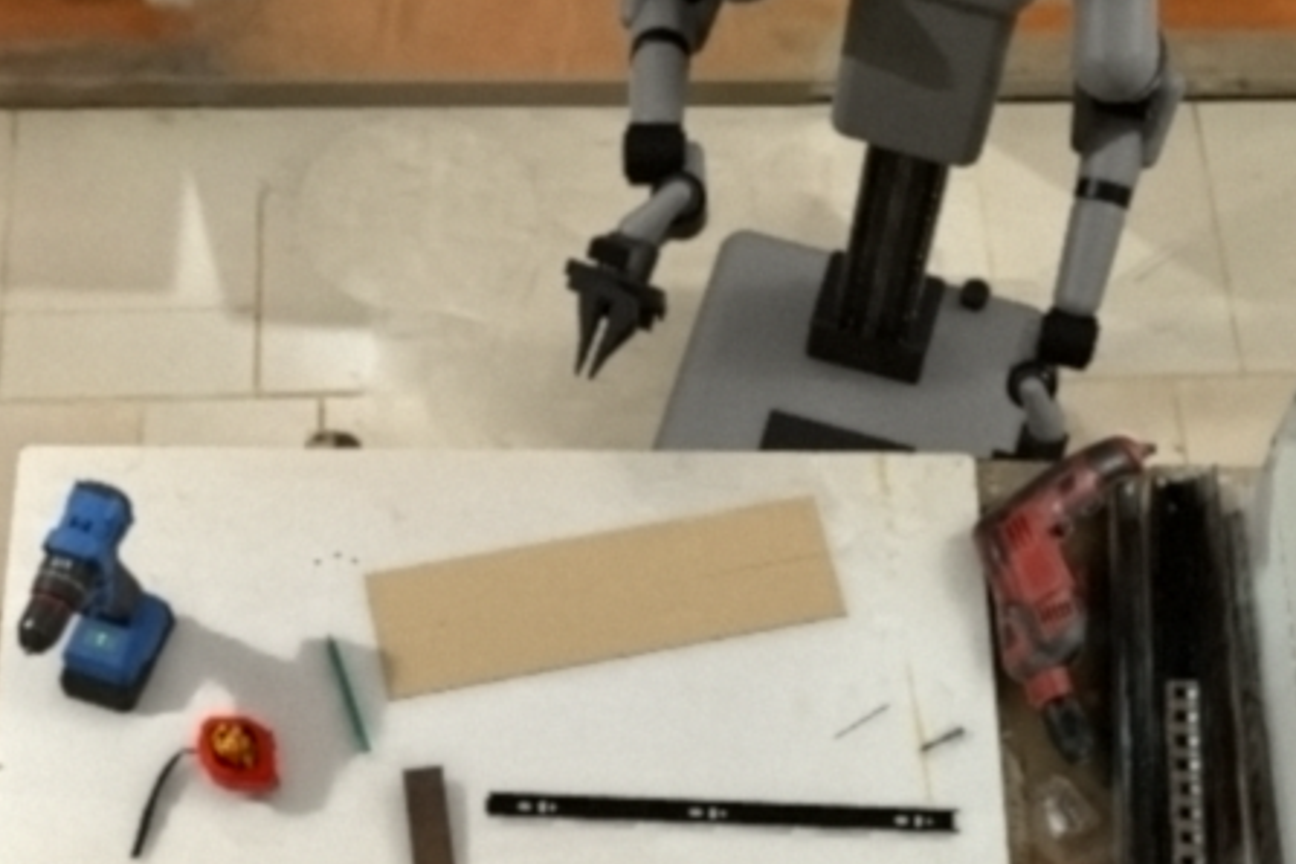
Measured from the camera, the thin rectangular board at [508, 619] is 232 centimeters away.
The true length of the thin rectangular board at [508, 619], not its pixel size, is 45 centimeters.
